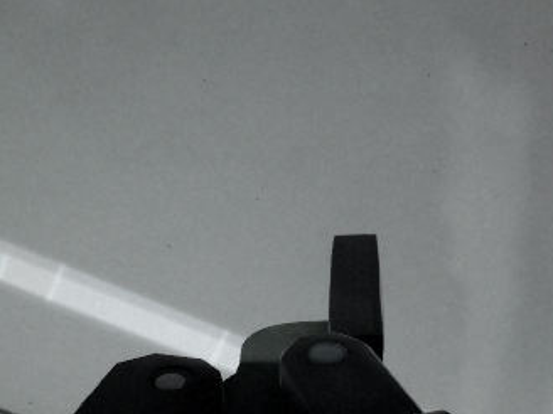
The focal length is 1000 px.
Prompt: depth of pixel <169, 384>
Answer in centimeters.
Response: I'd say 11.7 centimetres.

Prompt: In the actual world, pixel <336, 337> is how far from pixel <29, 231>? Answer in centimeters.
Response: Just about 14.6 centimetres.

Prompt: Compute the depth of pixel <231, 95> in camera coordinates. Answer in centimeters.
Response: Somewhere near 23.7 centimetres.

